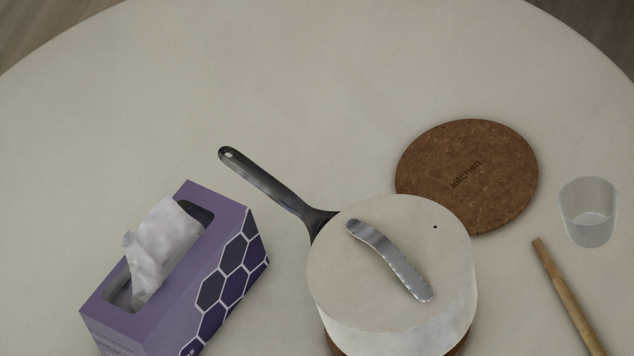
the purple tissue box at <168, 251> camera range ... 2.17 meters.
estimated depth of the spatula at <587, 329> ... 2.14 meters.
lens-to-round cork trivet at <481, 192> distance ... 2.29 meters.
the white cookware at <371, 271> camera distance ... 2.11 meters.
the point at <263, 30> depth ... 2.55 meters.
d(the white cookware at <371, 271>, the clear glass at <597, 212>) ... 0.33 meters.
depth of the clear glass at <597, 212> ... 2.25 meters.
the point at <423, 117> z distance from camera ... 2.40 meters.
